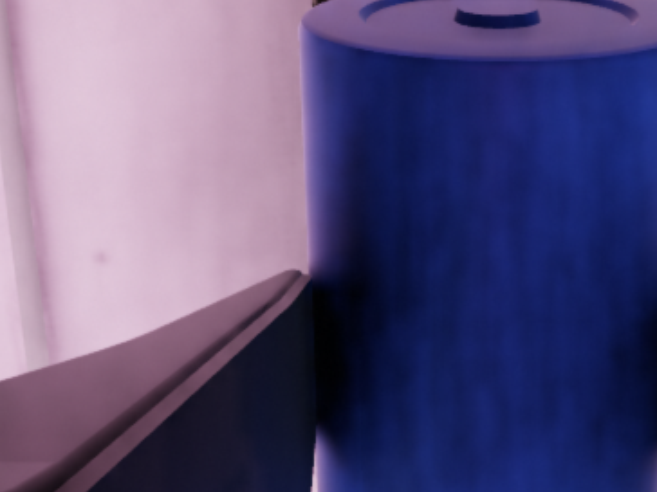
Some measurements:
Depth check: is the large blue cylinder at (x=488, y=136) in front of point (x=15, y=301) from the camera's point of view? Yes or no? yes
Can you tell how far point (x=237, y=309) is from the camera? 72 millimeters
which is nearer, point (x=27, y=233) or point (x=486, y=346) point (x=486, y=346)
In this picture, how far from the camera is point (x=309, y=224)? 91 millimeters
